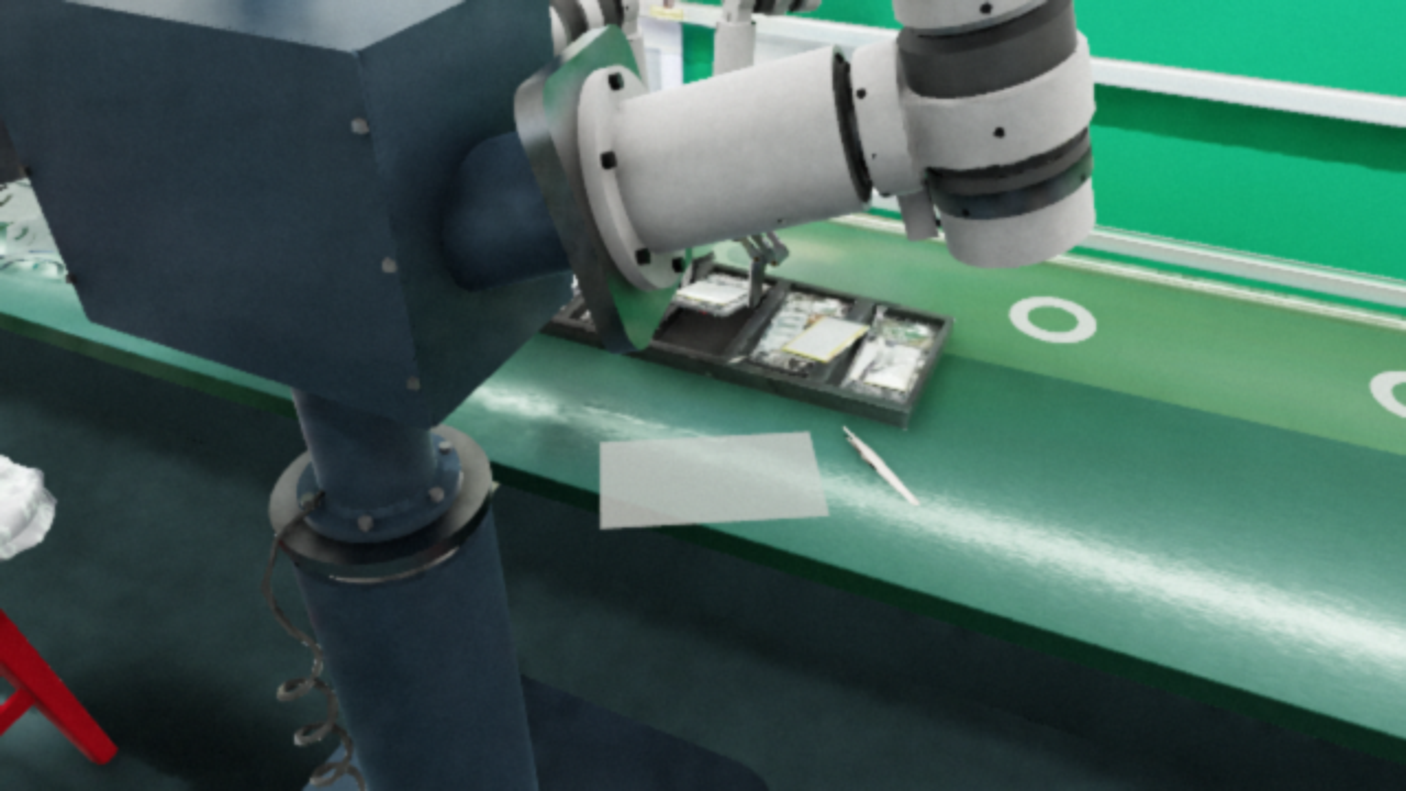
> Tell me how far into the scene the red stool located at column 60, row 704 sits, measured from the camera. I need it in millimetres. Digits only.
1480
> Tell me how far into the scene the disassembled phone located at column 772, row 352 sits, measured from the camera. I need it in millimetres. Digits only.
1116
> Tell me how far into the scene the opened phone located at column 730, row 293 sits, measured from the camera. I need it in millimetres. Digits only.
1170
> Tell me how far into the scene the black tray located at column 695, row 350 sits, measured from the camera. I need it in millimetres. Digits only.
1138
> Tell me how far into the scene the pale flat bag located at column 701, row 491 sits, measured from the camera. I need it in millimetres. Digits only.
970
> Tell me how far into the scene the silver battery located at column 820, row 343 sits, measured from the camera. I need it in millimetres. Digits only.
1121
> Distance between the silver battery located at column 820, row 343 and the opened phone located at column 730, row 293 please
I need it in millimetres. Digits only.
122
